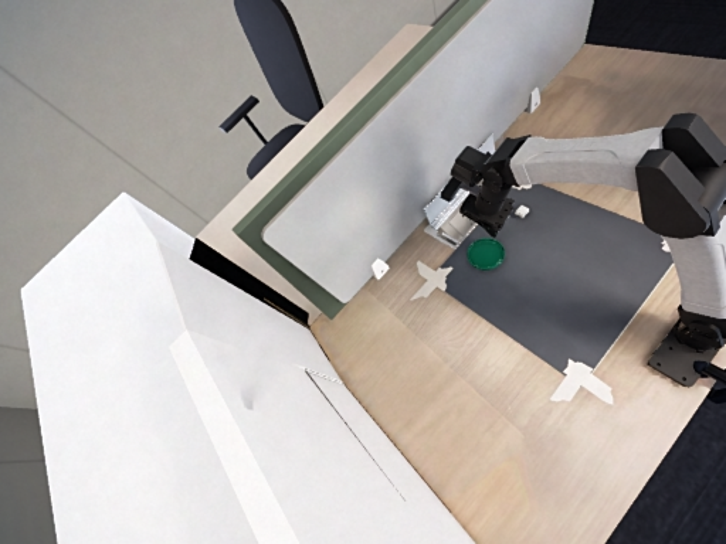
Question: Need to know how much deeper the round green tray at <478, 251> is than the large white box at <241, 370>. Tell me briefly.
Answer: That's about 41.6cm.

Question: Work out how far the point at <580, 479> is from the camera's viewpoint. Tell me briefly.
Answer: The point at <580, 479> sits about 58.3cm away.

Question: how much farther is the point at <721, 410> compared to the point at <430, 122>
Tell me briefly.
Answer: by 36.8cm

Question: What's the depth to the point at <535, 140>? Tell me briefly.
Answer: Around 51.7cm.

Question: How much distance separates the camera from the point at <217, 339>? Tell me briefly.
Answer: The camera is 44.9cm from the point at <217, 339>.

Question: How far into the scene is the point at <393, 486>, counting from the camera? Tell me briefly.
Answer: 50.9cm.

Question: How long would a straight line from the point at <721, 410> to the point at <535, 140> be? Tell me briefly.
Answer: The distance is about 130.4cm.

